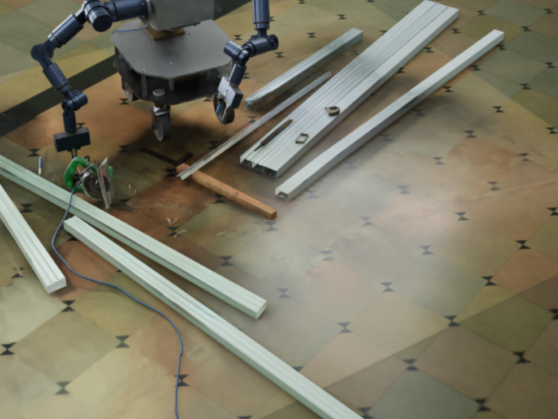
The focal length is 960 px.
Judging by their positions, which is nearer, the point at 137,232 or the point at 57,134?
the point at 137,232

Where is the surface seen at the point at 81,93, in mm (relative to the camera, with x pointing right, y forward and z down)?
(-906, 4386, -533)

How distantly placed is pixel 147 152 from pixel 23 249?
34.81 inches

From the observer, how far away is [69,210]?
4298 millimetres

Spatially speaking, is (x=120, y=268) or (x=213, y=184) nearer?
(x=120, y=268)

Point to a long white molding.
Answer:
[169, 255]

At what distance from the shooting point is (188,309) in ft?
12.446

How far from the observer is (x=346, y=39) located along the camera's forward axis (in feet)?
18.086

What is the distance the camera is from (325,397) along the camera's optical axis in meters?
3.468

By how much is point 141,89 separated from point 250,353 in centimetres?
160.4

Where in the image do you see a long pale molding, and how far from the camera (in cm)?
[313, 392], 348.5 cm

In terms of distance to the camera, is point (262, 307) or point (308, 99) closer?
point (262, 307)

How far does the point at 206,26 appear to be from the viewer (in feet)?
15.853

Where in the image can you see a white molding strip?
(286, 188)

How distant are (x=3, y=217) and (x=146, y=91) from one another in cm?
92.9

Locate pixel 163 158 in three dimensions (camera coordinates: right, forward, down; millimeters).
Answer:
(-559, 4641, -249)

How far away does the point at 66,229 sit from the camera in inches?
165.22

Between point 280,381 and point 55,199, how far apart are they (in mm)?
1458

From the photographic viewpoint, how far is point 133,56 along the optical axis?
458.0 cm

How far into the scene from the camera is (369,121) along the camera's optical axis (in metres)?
4.869
